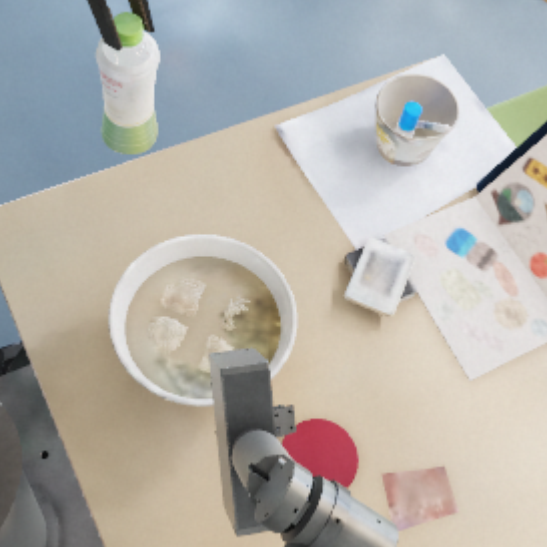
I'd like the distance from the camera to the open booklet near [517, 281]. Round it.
~1.3 meters.

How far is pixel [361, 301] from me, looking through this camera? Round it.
~1.2 meters.

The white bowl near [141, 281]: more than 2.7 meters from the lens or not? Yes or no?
No.

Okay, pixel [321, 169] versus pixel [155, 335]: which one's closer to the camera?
Pixel [155, 335].

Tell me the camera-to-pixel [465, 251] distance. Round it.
~1.3 meters.

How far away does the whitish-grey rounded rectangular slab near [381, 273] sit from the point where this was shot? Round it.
~1.2 meters.

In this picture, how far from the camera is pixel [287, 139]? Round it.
~1.3 meters.

